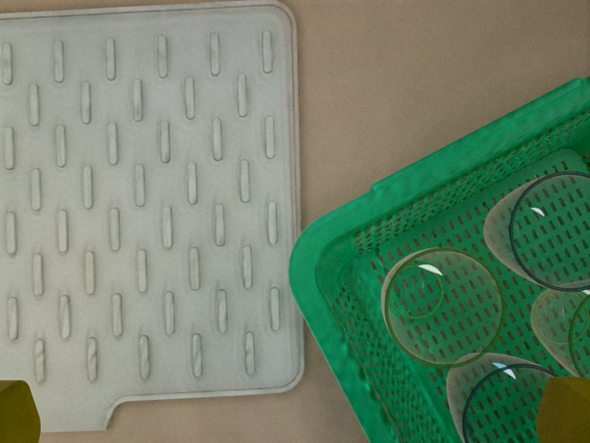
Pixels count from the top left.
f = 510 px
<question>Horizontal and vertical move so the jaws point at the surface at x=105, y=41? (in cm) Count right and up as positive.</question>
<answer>(-14.8, 2.0)</answer>
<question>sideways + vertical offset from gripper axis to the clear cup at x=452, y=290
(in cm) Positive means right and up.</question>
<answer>(11.7, -14.1)</answer>
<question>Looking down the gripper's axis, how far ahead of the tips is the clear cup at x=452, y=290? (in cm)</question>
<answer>24.2</answer>
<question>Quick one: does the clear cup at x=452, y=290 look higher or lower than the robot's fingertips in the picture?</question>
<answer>higher</answer>
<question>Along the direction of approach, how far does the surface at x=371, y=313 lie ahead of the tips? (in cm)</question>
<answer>24.7</answer>
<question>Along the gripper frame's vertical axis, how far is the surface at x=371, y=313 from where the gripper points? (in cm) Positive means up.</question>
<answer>-16.6</answer>
